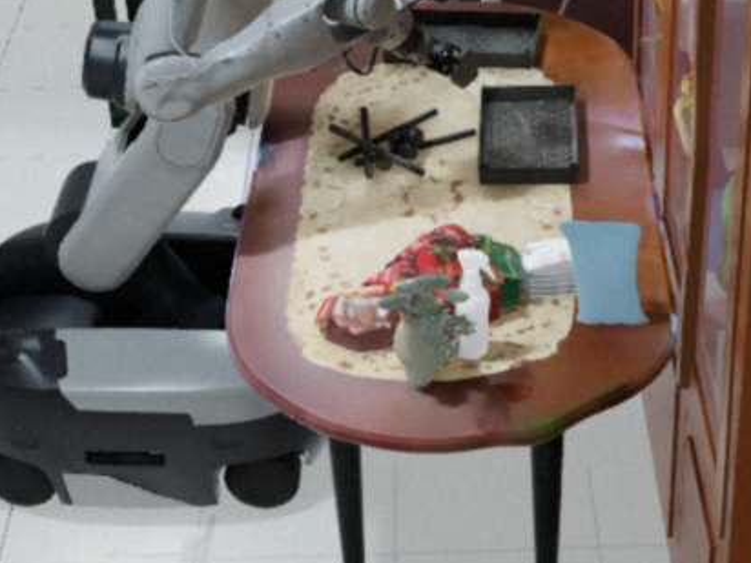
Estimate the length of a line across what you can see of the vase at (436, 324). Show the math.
Physical span: about 10.7 cm
Opposite edges: (393, 340), (462, 315)
Span in the image = sqrt((462 - 393)^2 + (340 - 315)^2) = 73 px
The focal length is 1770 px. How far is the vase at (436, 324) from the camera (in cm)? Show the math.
Depth = focal length * physical span / span in the image = 1770 * 10.7 / 73 = 259.4 cm
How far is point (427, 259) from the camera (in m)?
2.646
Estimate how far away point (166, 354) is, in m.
3.179
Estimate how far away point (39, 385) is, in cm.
316.3
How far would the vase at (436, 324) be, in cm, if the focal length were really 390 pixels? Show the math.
Depth = focal length * physical span / span in the image = 390 * 10.7 / 73 = 57.2 cm
